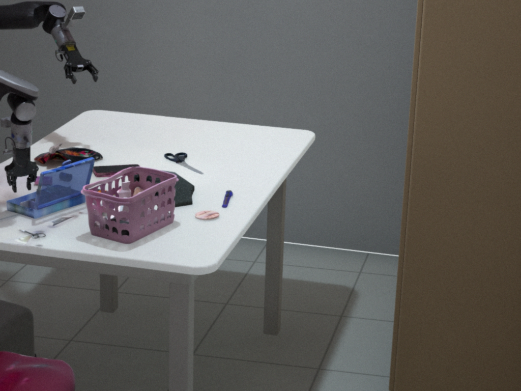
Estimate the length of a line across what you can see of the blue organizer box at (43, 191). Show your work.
Real size ≈ 24.8 cm
Endpoints: (6, 204), (91, 176)
Apparent size = √((91 − 6)² + (204 − 176)²) = 89 px
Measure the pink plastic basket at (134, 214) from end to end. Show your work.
Real size ≈ 25.4 cm
Endpoints: (88, 222), (174, 186)
Apparent size = √((174 − 88)² + (222 − 186)²) = 93 px
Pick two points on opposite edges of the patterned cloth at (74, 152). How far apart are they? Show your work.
Real size ≈ 17.9 cm
Endpoints: (42, 153), (98, 152)
Apparent size = √((98 − 42)² + (153 − 152)²) = 56 px
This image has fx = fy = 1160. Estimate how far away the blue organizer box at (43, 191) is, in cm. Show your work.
Distance from the camera = focal length × real size ÷ apparent size = 1160 × 24.8 ÷ 89 = 323.2 cm
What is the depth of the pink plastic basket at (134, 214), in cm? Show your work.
Distance from the camera = focal length × real size ÷ apparent size = 1160 × 25.4 ÷ 93 = 316.8 cm
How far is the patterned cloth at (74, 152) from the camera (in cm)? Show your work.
Distance from the camera = focal length × real size ÷ apparent size = 1160 × 17.9 ÷ 56 = 370.8 cm
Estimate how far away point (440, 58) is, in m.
3.358
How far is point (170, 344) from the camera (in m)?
3.111
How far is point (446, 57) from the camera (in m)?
3.353
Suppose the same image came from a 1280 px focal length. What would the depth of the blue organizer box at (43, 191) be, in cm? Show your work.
Distance from the camera = focal length × real size ÷ apparent size = 1280 × 24.8 ÷ 89 = 356.7 cm
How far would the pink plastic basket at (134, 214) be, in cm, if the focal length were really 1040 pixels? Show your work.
Distance from the camera = focal length × real size ÷ apparent size = 1040 × 25.4 ÷ 93 = 284.0 cm
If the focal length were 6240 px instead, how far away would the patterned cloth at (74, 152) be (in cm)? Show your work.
Distance from the camera = focal length × real size ÷ apparent size = 6240 × 17.9 ÷ 56 = 1994.6 cm
